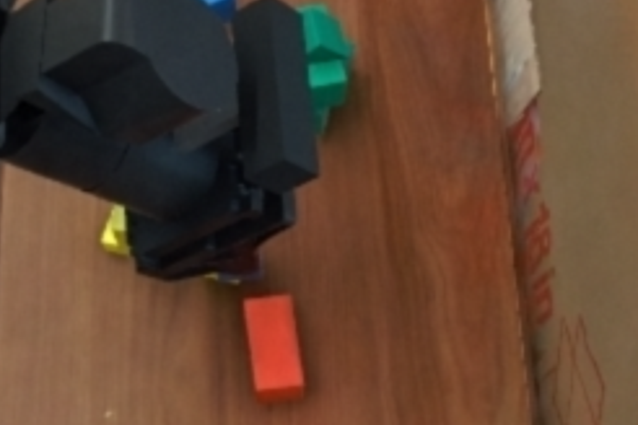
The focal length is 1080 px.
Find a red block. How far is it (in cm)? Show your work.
Location: (278, 340)
Endpoints: (267, 298), (281, 401)
Size in pixels = √((281 − 267)² + (401 − 298)²) = 104 px
True size ≈ 6.4 cm
Distance = focal length × true size / size in pixels = 1080 × 6.4 / 104 = 66.5 cm
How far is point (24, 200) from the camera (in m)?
0.709
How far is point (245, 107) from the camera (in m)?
0.508
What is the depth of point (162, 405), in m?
0.672
